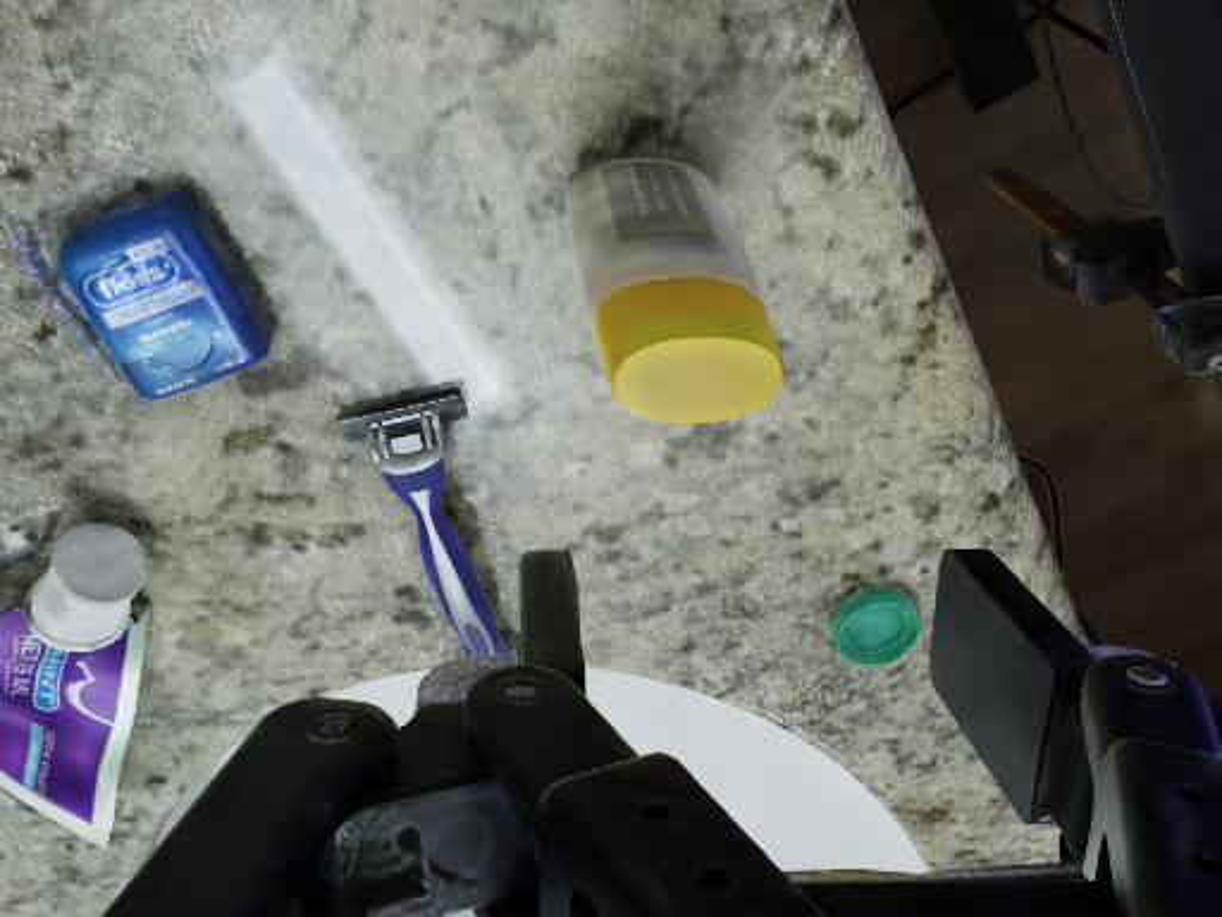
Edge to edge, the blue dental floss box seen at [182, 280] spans 4.2 cm.
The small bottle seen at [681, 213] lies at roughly 28.7 cm from the camera.
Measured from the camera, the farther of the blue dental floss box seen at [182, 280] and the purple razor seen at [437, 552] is the purple razor.
